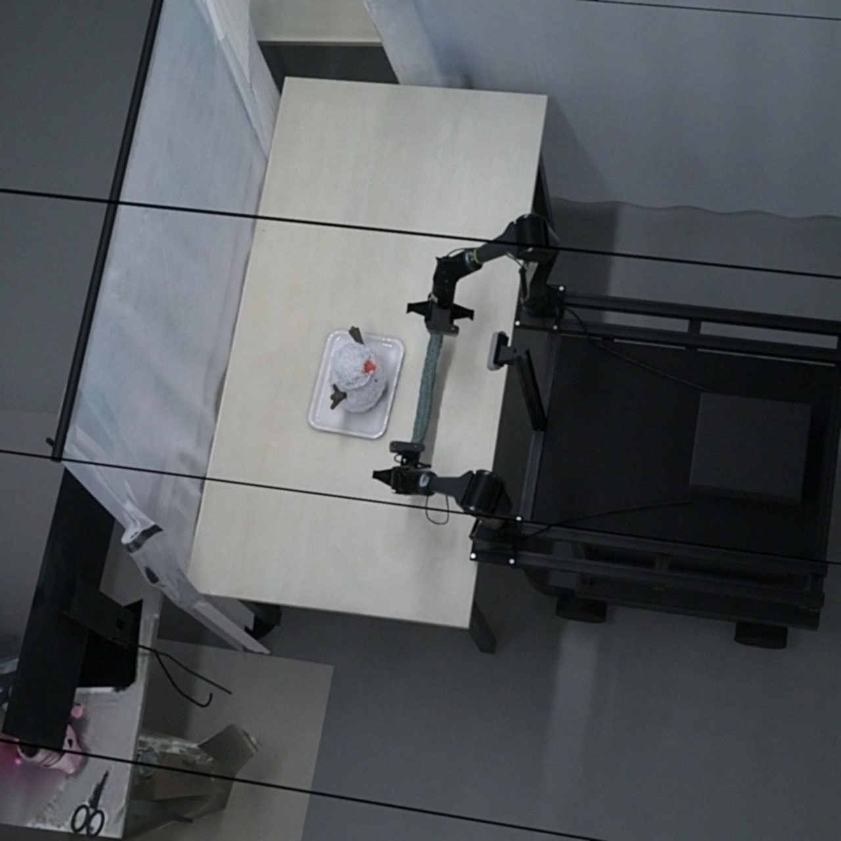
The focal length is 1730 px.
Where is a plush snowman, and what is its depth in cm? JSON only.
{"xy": [361, 384], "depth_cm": 420.4}
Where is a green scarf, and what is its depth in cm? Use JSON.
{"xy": [418, 423], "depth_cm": 420.4}
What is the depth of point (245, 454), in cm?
433.7
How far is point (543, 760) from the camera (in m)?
4.733
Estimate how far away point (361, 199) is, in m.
4.507
